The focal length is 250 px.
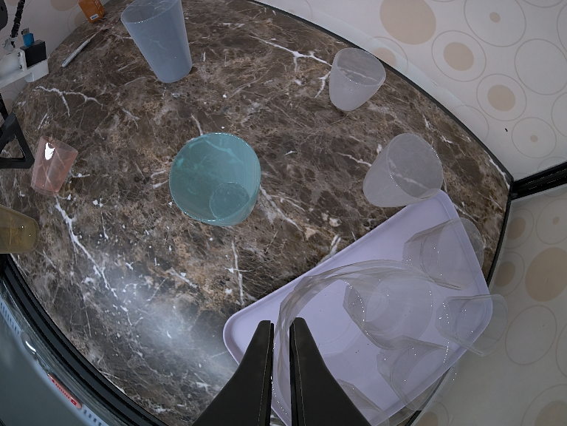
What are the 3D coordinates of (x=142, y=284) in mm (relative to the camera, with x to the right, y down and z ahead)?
(-187, 94, 280)

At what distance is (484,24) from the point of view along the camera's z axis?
21.0cm

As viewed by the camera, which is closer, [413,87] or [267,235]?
[267,235]

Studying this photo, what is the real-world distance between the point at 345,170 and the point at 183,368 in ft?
1.148

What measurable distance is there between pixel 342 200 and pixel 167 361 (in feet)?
1.057

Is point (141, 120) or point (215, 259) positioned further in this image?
point (141, 120)

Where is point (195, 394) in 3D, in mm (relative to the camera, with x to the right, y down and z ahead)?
(-120, 247, 258)

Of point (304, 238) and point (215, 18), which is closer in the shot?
point (304, 238)

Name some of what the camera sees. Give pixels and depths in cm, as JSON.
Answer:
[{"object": "pink glass", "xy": [62, 157], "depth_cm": 25.2}, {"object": "frosted clear glass", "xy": [404, 163], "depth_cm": 29.2}, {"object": "teal green glass", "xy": [221, 160], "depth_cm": 25.5}, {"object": "tall blue-grey glass", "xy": [170, 45], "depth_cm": 25.7}]

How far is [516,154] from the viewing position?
1.146 feet

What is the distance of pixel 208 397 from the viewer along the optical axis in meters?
0.259

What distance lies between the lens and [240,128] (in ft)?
1.080

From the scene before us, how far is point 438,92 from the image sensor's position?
391 millimetres

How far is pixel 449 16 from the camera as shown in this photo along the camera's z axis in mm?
242

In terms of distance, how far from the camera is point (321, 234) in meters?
0.312

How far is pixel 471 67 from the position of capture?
0.962 feet

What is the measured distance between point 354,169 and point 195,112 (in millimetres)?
245

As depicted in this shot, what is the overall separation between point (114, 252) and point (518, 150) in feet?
2.476
